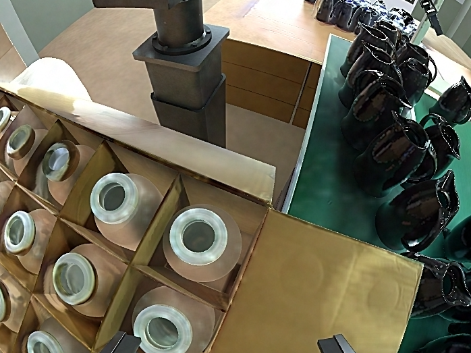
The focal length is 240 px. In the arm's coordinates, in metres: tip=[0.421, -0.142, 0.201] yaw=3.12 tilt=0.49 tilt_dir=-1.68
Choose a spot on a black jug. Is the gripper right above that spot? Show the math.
Black jug: pixel (428, 210)
Going straight down, the gripper lands at: (228, 316)
Offset right in the picture ~ 0.365 m
Offset up in the picture ~ 0.121 m
Picture right, in the arm's axes = (cos(yaw), sin(yaw)) = (cos(3.12), sin(3.12)) = (-1.000, 0.022)
Picture up, in the arm's axes = (-sin(yaw), cos(yaw)) = (-0.022, -1.000)
Move = offset right * picture right + offset up * picture up = 0.365 * (-1.000, 0.022) + 0.121 * (-0.022, -1.000) = (-0.368, -0.113) m
New position = tip + move = (0.421, -0.142) + (-0.368, -0.113) = (0.053, -0.255) m
Length of the move = sqrt((-0.368)**2 + (-0.113)**2) = 0.385 m
Lined up (within 0.02 m)? 0.385 >= 0.02, so no
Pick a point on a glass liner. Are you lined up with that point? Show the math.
Glass liner: pixel (208, 228)
Going straight down, the gripper lands at: (228, 316)
Offset right in the picture ~ -0.031 m
Offset up in the picture ~ 0.117 m
Picture right, in the arm's axes = (cos(yaw), sin(yaw)) = (cos(3.12), sin(3.12)) = (-1.000, 0.022)
Picture up, in the arm's axes = (-sin(yaw), cos(yaw)) = (-0.022, -1.000)
Move = offset right * picture right + offset up * picture up = -0.031 * (-1.000, 0.022) + 0.117 * (-0.022, -1.000) = (0.028, -0.118) m
New position = tip + move = (0.421, -0.142) + (0.028, -0.118) = (0.449, -0.260) m
Length of the move = sqrt(0.028**2 + (-0.118)**2) = 0.121 m
Lined up (within 0.02 m)? 0.121 >= 0.02, so no
